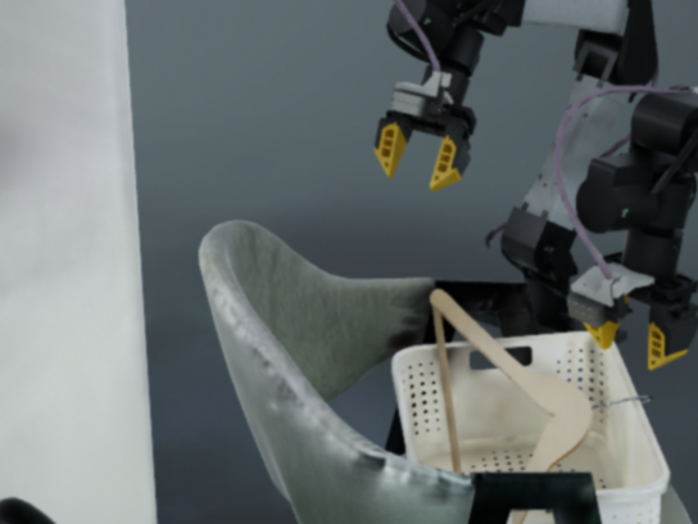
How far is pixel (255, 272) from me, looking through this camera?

7.0 ft, roughly.

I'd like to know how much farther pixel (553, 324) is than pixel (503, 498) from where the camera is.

Pixel (553, 324) is 2.2 ft farther back.

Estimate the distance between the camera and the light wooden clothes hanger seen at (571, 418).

Somewhere near 7.0 ft.

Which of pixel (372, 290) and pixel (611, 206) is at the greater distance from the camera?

Pixel (372, 290) is the more distant one.

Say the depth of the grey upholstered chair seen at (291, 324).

7.3 ft from the camera.

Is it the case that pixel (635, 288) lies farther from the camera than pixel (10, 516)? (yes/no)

Yes.

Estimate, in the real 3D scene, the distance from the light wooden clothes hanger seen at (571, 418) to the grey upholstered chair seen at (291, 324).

Approximately 1.1 ft.

